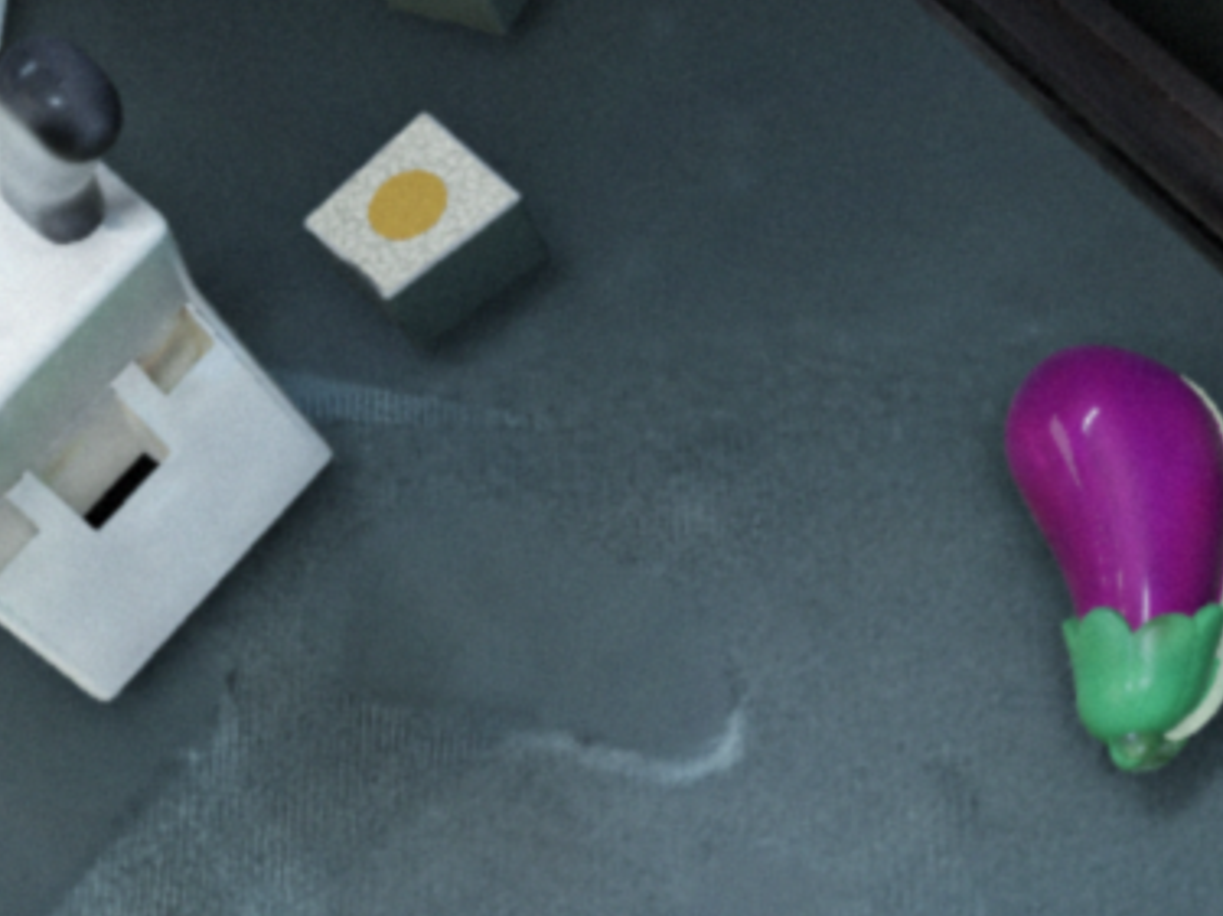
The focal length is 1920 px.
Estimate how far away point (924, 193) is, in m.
0.420
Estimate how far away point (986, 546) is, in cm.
38.5
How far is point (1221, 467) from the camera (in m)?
0.354
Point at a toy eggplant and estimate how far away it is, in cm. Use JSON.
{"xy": [1087, 444], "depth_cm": 34.8}
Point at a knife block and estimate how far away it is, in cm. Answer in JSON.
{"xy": [86, 506], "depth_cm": 42.4}
